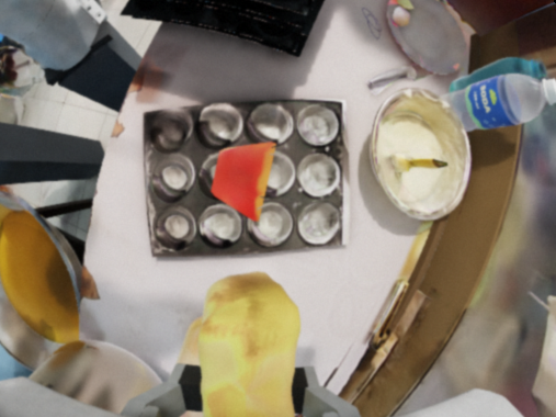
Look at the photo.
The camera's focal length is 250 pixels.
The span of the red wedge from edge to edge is 0.09m.
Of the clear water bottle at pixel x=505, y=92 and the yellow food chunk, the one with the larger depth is the clear water bottle.
